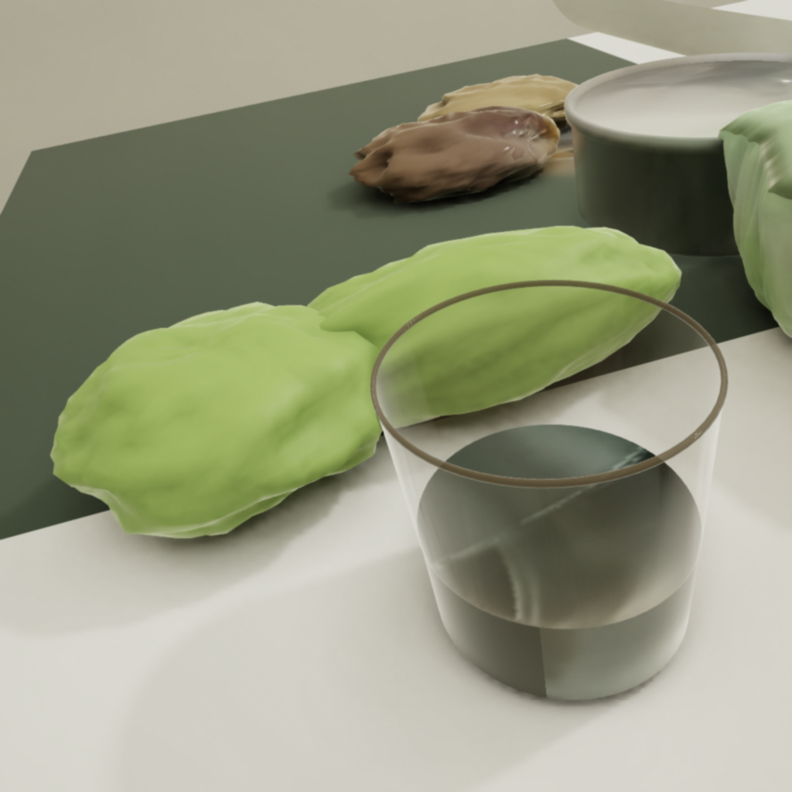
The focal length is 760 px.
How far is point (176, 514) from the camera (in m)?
0.238
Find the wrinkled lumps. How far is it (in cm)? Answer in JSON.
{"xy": [479, 151], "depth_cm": 48.9}
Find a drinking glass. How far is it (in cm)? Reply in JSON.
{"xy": [588, 604], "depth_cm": 17.6}
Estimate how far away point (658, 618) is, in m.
0.189
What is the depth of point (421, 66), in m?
0.938
